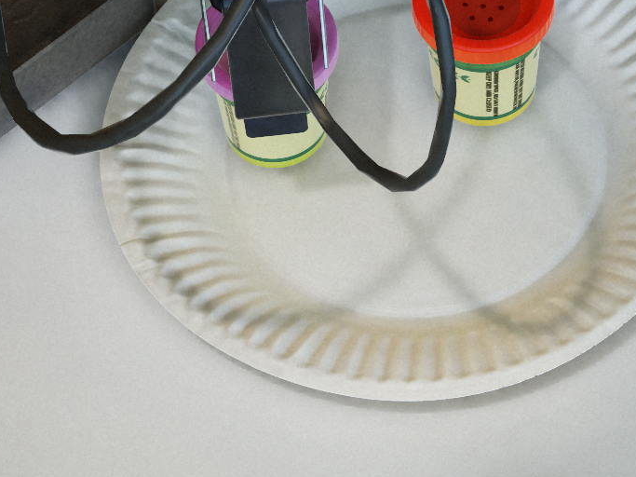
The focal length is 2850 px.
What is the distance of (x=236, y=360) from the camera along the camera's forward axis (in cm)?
101.2

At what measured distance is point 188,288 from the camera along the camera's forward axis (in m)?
1.012

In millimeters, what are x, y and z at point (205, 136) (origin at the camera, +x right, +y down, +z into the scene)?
(-42, -38, 1062)

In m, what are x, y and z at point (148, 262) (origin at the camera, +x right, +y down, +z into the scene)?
(-0.060, 0.008, 1.017)

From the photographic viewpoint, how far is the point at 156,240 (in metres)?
1.023

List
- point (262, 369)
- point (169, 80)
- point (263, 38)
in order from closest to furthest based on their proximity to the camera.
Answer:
point (263, 38) < point (262, 369) < point (169, 80)

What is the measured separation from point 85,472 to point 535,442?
0.514 ft

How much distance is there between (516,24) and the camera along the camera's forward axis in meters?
1.024

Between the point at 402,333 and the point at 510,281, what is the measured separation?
1.79 inches

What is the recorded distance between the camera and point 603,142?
1053 millimetres

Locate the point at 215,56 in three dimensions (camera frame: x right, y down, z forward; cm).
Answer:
(-2.7, -4.8, 75.1)

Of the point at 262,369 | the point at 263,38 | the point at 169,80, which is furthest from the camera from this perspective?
the point at 169,80

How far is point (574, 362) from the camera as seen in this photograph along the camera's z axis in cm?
100.4

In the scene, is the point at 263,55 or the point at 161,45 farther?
the point at 161,45

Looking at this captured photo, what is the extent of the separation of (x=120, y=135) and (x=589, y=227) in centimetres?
30.6

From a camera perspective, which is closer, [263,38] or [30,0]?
[263,38]

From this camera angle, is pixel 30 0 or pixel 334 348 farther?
pixel 30 0

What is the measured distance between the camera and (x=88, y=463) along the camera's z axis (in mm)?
993

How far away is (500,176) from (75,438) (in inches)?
7.25

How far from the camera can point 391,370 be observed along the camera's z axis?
986mm

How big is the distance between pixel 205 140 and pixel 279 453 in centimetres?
13.5

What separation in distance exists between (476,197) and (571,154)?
4.0 cm

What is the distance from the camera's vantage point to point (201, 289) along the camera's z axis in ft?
3.314
